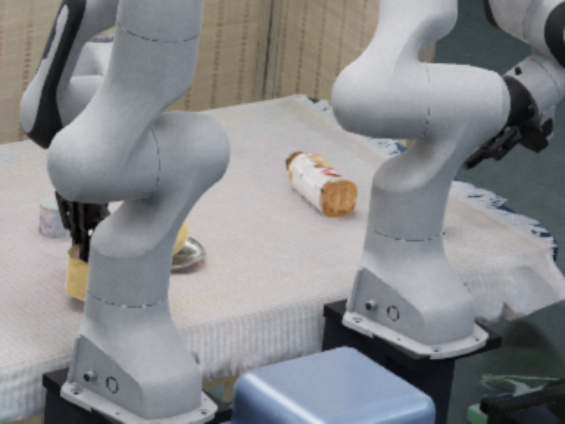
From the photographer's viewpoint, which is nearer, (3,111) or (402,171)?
(402,171)

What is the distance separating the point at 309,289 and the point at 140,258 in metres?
0.559

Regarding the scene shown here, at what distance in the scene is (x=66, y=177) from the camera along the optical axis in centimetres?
374.4

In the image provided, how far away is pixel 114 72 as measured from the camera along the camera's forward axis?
147.07 inches

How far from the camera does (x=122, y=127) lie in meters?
3.734

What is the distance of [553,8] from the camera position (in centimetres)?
453.5

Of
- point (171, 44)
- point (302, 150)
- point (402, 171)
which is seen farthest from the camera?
point (302, 150)

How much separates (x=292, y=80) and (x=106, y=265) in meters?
1.560

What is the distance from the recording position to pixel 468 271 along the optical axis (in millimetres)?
4458

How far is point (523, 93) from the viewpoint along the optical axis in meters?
4.572

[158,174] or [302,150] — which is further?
[302,150]

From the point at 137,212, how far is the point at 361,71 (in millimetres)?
429

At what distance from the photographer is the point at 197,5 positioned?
145.56 inches

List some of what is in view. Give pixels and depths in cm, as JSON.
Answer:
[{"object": "amber drink bottle", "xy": [305, 165], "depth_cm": 463.6}]

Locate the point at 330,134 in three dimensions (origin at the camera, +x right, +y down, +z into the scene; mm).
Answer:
(81, -131, 4927)

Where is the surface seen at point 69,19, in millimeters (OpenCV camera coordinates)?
(-286, -258, 3898)

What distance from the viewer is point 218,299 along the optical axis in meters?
4.263

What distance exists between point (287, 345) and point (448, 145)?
0.400m
